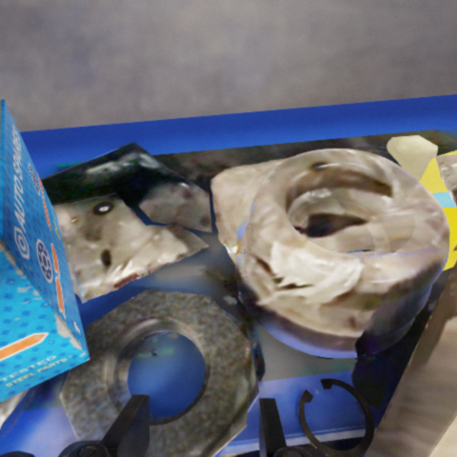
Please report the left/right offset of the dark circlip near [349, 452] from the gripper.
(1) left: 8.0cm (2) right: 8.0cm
(2)
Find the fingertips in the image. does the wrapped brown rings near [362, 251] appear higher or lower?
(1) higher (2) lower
(1)
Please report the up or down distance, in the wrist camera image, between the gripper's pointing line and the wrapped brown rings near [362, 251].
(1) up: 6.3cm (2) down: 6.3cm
(1)
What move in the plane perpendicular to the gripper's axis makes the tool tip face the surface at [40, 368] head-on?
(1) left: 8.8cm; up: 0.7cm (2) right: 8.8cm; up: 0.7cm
(1)
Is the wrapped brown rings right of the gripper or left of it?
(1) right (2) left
(1)
